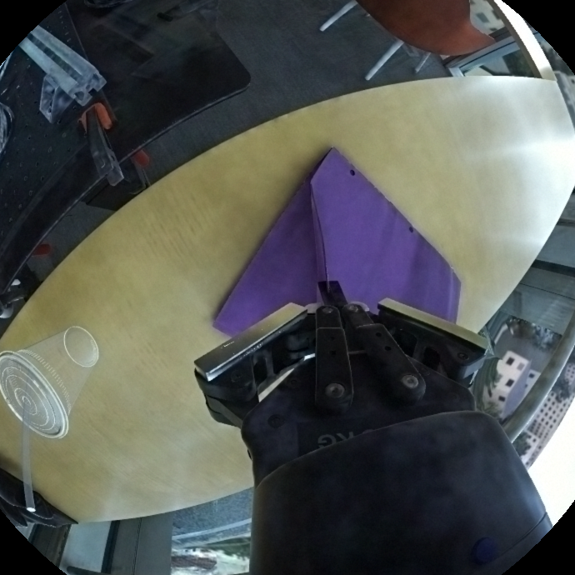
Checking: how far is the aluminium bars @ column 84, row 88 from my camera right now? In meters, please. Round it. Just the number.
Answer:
0.14
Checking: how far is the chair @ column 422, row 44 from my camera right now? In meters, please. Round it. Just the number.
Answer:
0.53
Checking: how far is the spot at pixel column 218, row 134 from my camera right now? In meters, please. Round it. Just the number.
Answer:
0.84
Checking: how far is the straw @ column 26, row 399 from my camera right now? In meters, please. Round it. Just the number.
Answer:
0.12
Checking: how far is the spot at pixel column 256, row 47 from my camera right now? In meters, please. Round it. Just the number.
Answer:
0.76
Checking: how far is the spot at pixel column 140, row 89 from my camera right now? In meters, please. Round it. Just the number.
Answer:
0.18
